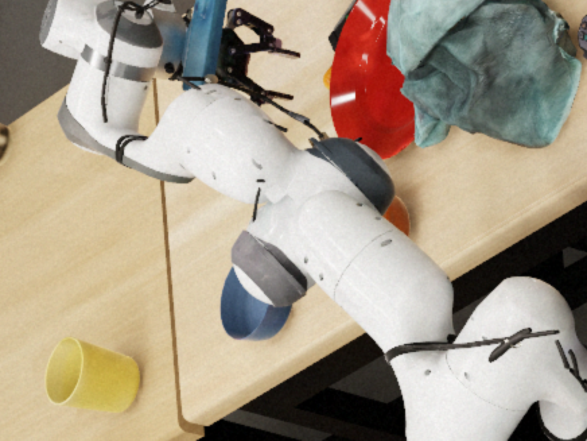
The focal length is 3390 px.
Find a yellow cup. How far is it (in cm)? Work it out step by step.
Pixel: (97, 376)
Edges: (47, 365), (135, 394)
Span in the image = sqrt((135 - 47)**2 + (394 - 365)**2) = 93 px
True span ~ 13.2 cm
Distance = focal length * true span / span in the image = 3390 * 13.2 / 93 = 481.2 cm
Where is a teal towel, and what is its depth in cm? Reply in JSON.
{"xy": [497, 41], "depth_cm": 407.4}
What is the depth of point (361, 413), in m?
4.681
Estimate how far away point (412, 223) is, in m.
4.244
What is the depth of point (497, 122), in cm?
407.4
